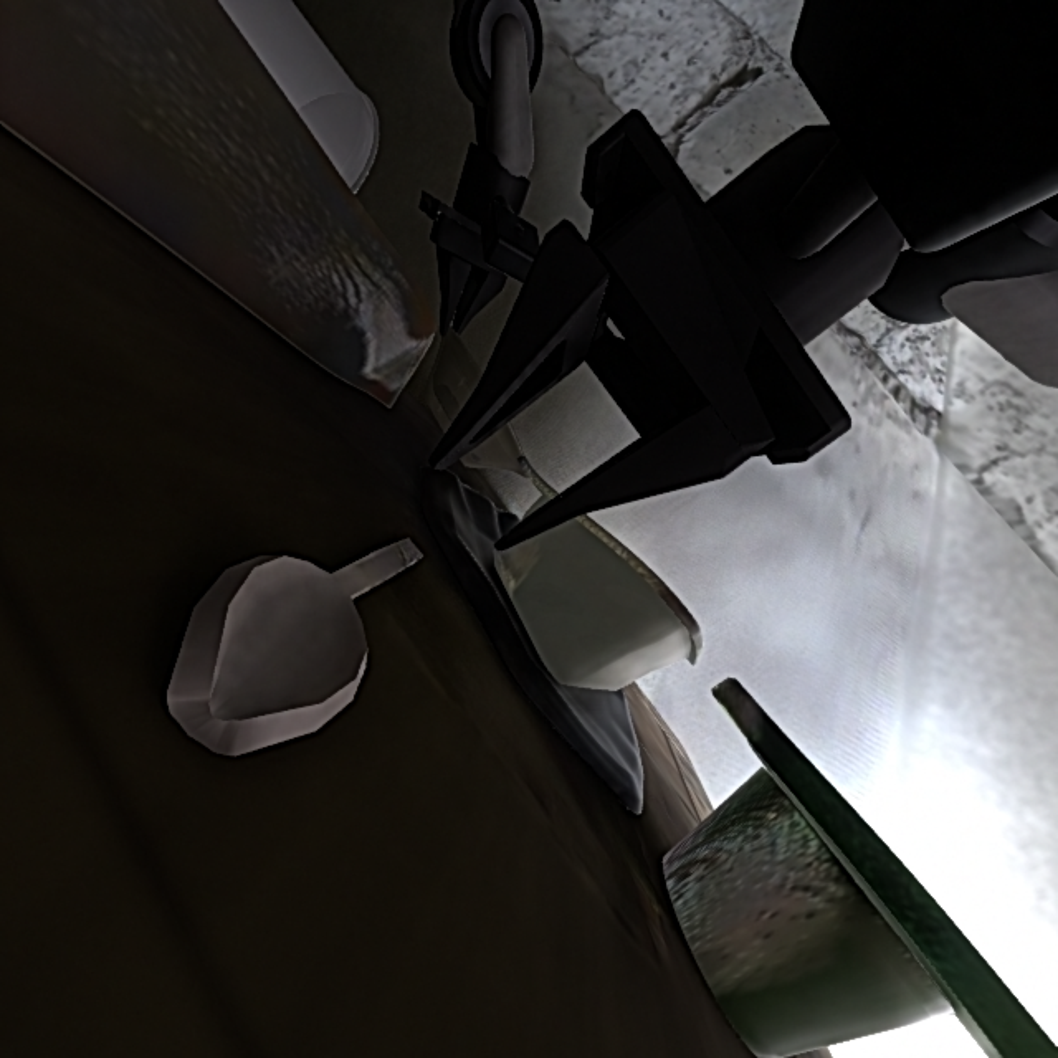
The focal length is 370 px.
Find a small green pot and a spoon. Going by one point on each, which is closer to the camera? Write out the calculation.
Small green pot: at (787, 984), depth ≈ 12.8 cm
Spoon: at (308, 650), depth ≈ 7.5 cm
Compare the depths: 7.5 < 12.8
Closer to the camera: spoon
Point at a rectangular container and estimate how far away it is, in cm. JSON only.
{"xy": [584, 643], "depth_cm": 19.6}
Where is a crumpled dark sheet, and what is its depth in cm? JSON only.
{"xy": [579, 728], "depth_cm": 18.3}
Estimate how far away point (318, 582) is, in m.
0.091
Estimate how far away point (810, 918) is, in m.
0.129
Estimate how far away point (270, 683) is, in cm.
6.4
